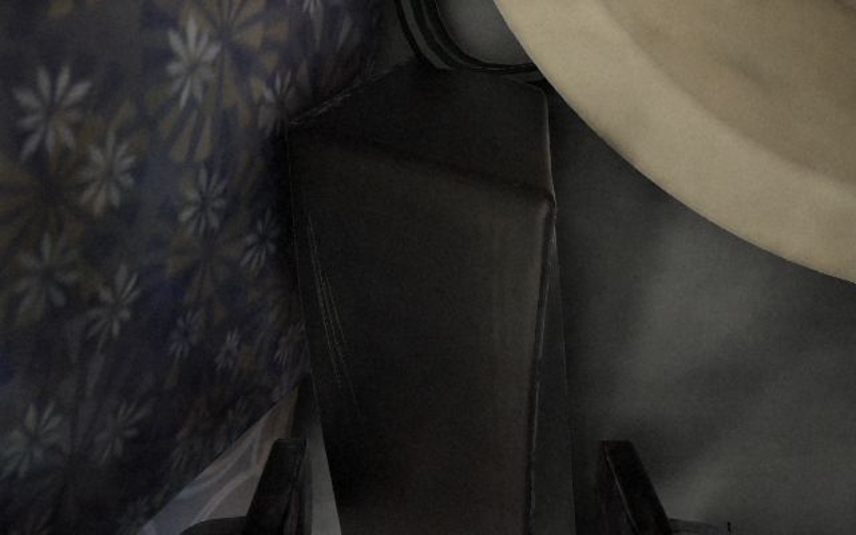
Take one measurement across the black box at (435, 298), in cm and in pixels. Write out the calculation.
Real span ≈ 5.1 cm
Edges: (302, 308), (560, 289)
Apparent span = √((560 - 302)² + (308 - 289)²) = 259 px
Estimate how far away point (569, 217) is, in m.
0.182
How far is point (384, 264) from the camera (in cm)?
14.2
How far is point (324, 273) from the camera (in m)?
0.154
